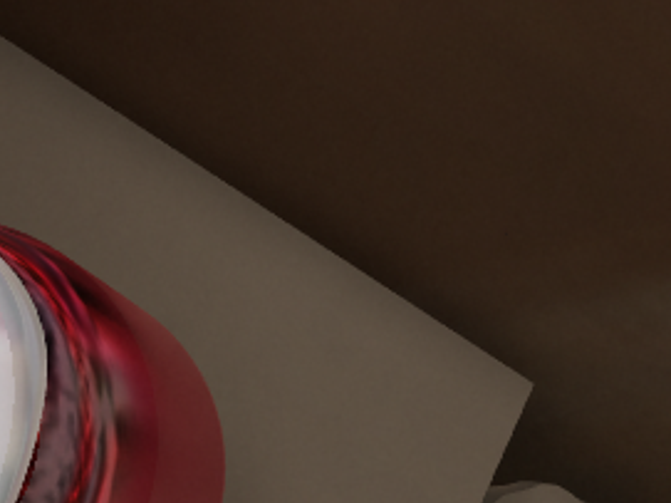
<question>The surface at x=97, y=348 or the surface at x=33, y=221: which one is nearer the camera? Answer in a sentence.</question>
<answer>Between the surface at x=97, y=348 and the surface at x=33, y=221, the one that comes first in depth is the surface at x=97, y=348.</answer>
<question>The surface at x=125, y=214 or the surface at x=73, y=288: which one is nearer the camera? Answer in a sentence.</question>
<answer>Between the surface at x=125, y=214 and the surface at x=73, y=288, the one that comes first in depth is the surface at x=73, y=288.</answer>
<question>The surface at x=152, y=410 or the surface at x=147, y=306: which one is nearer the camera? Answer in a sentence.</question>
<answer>Between the surface at x=152, y=410 and the surface at x=147, y=306, the one that comes first in depth is the surface at x=152, y=410.</answer>
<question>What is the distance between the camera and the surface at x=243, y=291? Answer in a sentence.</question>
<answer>The surface at x=243, y=291 has a depth from the camera of 48.9 cm.</answer>
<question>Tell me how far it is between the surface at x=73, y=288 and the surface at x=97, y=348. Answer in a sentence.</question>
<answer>Between the surface at x=73, y=288 and the surface at x=97, y=348, the distance is 0.7 cm.</answer>
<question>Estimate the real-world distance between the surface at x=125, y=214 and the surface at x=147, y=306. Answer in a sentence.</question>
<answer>The vector from the surface at x=125, y=214 to the surface at x=147, y=306 has a length of 1.1 cm.</answer>
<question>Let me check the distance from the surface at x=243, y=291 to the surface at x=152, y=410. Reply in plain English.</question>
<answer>Straight-line distance, the surface at x=243, y=291 to the surface at x=152, y=410: 8.7 cm.</answer>
